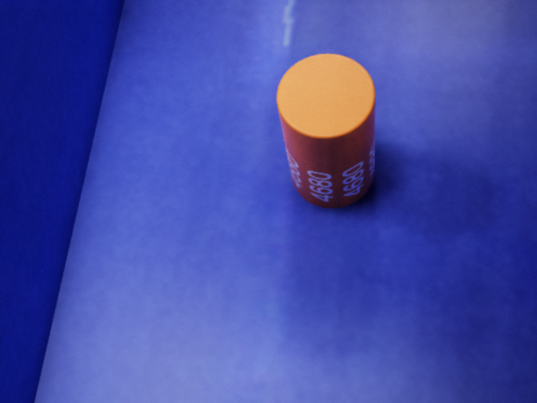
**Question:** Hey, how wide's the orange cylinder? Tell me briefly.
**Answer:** Around 42 millimeters, I'd say.

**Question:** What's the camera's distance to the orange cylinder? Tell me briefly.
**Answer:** Roughly 363 millimeters.

